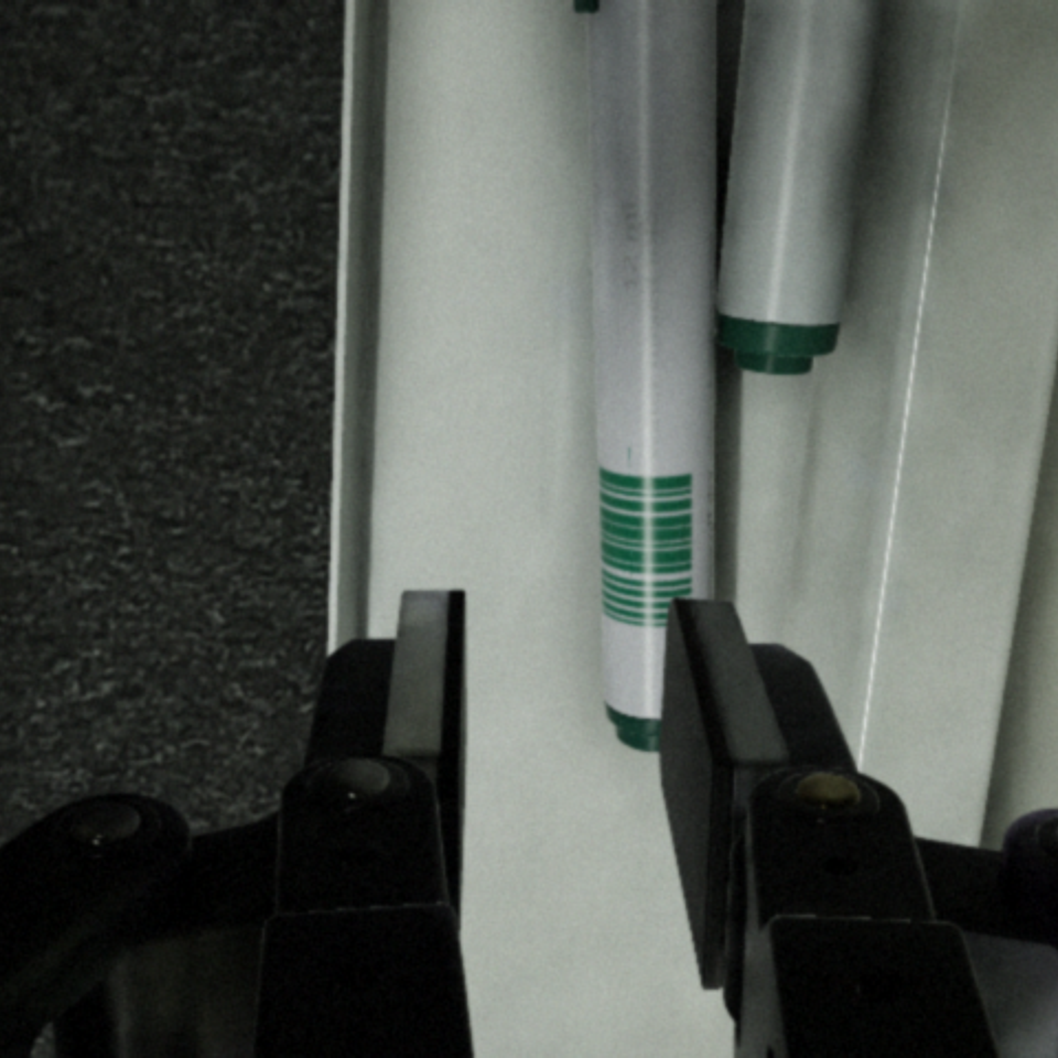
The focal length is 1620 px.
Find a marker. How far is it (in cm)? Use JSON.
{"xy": [651, 47], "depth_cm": 21.1}
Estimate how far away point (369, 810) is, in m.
0.121
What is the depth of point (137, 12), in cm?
83.0
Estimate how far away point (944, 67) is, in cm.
21.1
